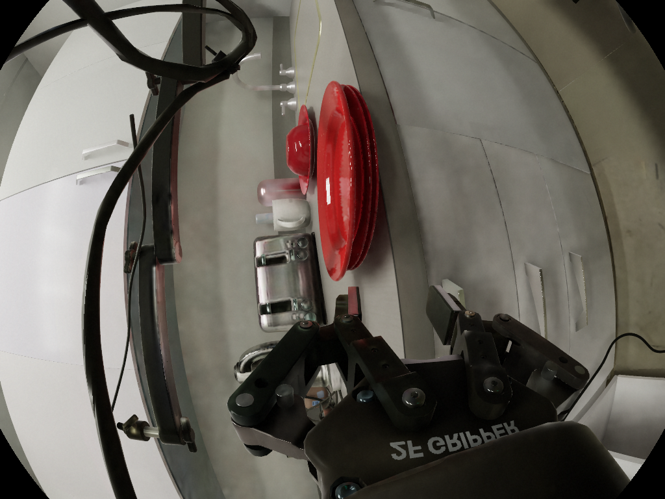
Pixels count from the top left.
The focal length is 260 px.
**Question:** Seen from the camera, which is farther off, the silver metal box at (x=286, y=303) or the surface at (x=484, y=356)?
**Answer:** the silver metal box at (x=286, y=303)

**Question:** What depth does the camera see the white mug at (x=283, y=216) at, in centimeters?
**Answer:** 73.2cm

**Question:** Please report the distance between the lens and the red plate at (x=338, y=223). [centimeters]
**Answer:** 39.7cm

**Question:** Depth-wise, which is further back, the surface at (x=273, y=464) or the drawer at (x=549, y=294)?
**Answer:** the surface at (x=273, y=464)

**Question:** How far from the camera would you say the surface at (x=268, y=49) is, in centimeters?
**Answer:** 105.8cm

